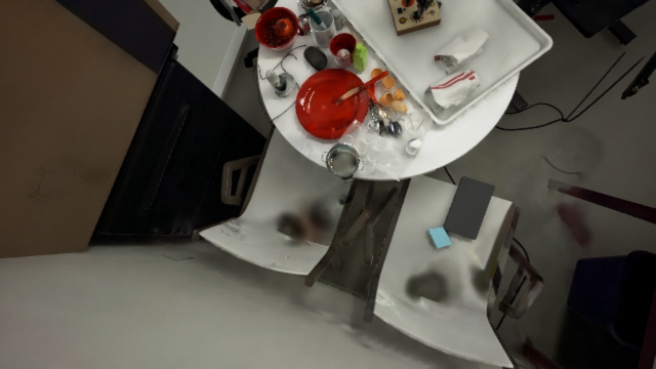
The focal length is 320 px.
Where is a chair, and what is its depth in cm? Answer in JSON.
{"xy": [280, 223], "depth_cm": 134.4}
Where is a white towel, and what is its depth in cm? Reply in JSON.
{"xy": [469, 44], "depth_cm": 100.9}
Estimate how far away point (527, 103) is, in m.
1.72
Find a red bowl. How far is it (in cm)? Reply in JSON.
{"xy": [259, 29], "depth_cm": 115.5}
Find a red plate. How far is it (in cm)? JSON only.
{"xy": [322, 108], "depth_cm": 110.8}
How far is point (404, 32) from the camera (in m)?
1.09
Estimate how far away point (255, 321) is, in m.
0.88
